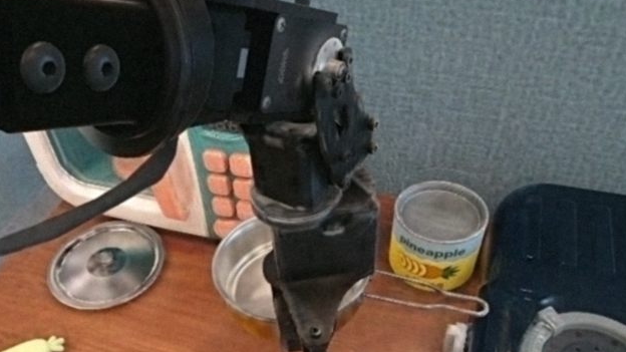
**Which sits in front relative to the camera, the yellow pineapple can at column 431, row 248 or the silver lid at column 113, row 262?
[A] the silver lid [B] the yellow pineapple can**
[B]

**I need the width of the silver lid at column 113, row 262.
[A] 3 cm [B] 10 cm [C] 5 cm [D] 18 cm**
[B]

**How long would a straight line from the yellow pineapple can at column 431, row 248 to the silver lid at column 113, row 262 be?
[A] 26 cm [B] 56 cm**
[A]

